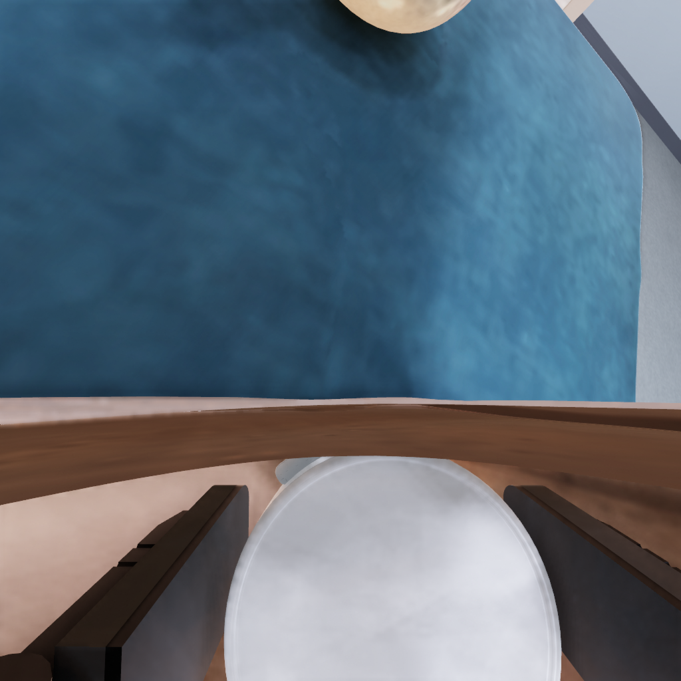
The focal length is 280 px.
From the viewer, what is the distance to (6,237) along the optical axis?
0.273 feet

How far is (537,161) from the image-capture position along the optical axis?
0.207 meters

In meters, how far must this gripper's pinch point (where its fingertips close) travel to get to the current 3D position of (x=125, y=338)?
0.094

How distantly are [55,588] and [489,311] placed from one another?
20.0 centimetres

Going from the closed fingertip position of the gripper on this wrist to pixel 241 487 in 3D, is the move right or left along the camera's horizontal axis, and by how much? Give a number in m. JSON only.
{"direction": "left", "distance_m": 0.029}

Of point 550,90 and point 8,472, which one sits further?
point 550,90

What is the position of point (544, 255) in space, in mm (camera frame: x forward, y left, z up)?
(191, -141, 59)

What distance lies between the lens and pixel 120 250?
3.70 inches

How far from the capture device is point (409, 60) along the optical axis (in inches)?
6.65

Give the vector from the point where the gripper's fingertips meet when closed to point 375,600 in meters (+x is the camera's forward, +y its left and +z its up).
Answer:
(-0.016, 0.003, 0.000)

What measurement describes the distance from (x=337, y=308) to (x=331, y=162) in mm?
73

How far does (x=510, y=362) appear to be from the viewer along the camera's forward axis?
0.161m

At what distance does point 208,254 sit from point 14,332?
0.194ft

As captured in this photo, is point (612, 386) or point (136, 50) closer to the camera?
point (136, 50)

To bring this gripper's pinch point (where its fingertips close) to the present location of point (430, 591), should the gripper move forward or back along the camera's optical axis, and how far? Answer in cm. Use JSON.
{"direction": "back", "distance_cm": 1.6}

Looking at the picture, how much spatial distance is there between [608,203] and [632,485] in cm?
28.9

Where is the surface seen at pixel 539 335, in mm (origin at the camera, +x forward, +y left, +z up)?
(175, -125, 3)

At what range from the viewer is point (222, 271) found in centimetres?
10.6

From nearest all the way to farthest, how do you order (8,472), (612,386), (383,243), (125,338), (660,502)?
(8,472)
(660,502)
(125,338)
(383,243)
(612,386)

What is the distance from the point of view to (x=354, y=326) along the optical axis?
125 millimetres

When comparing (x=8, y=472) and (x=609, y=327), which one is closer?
(x=8, y=472)

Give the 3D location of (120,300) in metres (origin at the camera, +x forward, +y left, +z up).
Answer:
(0.092, 0.073, 0.013)

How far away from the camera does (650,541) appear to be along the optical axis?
0.059 m

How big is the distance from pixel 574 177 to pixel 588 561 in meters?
0.292

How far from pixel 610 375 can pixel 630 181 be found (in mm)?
209

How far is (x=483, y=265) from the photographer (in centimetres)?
16.5

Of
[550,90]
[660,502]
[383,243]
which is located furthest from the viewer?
[550,90]
